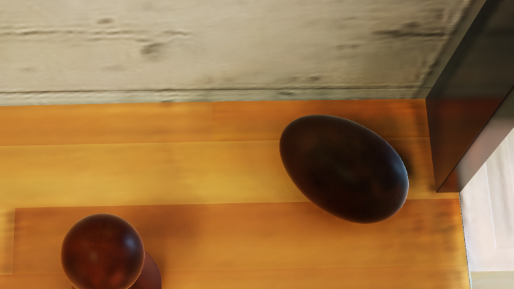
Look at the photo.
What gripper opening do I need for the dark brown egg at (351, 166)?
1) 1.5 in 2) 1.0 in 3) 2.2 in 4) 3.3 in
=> 1
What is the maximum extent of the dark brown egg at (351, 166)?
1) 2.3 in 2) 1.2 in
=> 1
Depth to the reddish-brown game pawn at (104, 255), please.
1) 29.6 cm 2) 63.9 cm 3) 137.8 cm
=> 1
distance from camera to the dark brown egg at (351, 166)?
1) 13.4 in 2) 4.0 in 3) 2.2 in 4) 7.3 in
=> 1
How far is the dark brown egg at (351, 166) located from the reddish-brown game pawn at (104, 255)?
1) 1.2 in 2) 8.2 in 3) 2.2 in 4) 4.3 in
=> 4
